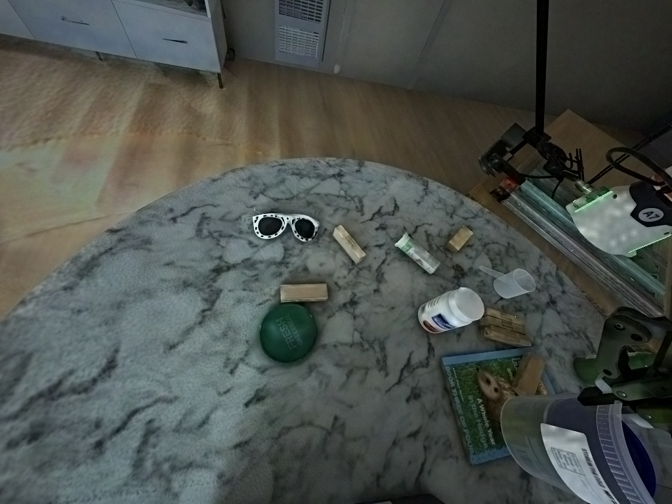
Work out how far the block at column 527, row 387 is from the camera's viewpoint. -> about 35.3 cm
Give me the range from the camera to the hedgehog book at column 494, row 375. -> about 36.8 cm
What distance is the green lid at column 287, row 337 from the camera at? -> about 33.0 cm
